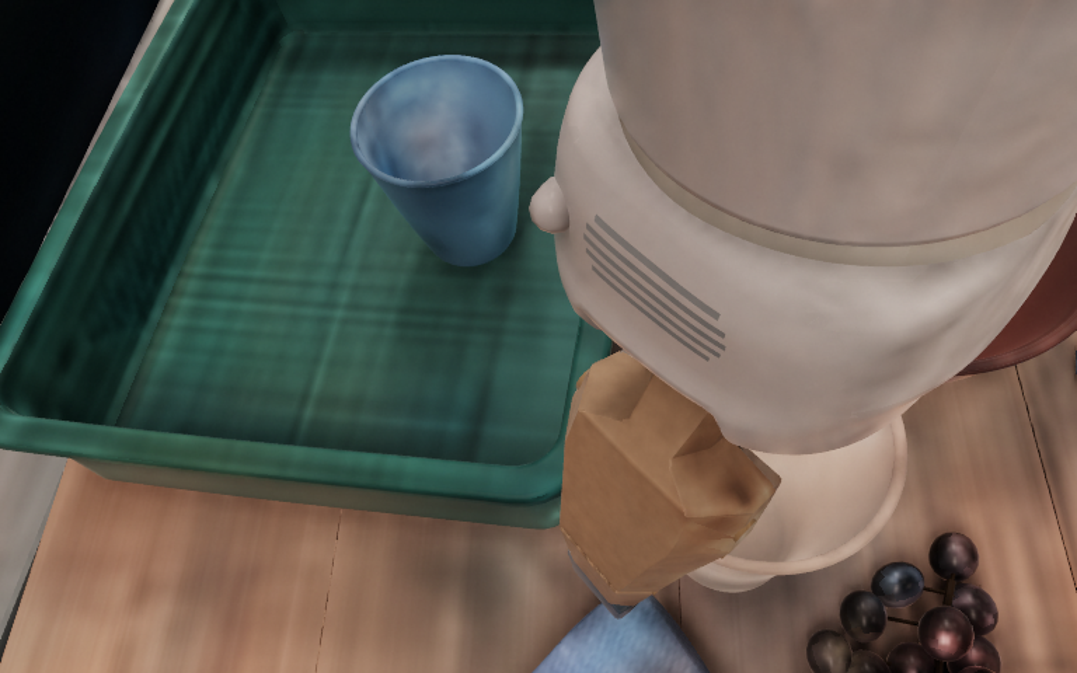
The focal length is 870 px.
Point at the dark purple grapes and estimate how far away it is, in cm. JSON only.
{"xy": [940, 631], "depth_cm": 30.7}
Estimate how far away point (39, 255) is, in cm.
38.7
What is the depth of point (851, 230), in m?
0.112
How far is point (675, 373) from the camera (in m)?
0.154
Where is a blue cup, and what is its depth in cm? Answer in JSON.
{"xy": [462, 157], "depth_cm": 44.7}
